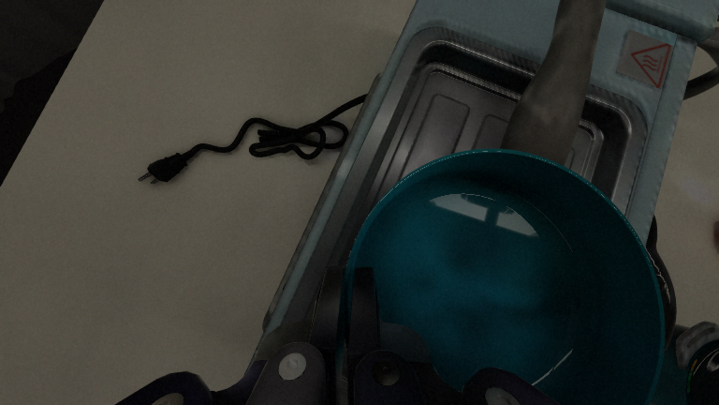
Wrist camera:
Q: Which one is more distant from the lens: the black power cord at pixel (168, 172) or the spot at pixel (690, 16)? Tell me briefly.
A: The black power cord at pixel (168, 172), I'd say.
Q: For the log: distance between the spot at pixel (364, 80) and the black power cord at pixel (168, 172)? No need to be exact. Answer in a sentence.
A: That's roughly 0.32 m.
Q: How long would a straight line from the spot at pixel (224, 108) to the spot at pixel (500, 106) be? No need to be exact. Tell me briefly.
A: Looks like 0.37 m.
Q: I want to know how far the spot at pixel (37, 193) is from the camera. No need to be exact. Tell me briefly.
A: About 0.33 m from the camera.
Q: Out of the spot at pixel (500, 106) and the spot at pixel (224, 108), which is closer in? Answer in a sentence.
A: The nearer one is the spot at pixel (500, 106).
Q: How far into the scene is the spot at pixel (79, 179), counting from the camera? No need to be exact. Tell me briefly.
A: Depth: 0.33 m.
